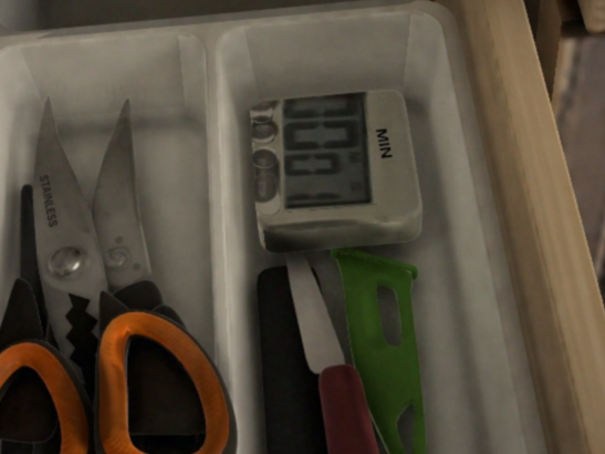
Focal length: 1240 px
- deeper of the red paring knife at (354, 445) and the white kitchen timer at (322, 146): The white kitchen timer.
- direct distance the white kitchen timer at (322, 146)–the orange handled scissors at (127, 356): 12.5 centimetres.
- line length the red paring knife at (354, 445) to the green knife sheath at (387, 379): 3.9 centimetres.
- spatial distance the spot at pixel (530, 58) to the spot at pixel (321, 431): 14.9 centimetres.
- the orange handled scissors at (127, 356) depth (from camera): 42.0 centimetres.
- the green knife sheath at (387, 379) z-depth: 45.1 centimetres.
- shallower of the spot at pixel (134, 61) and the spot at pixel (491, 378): The spot at pixel (491, 378).
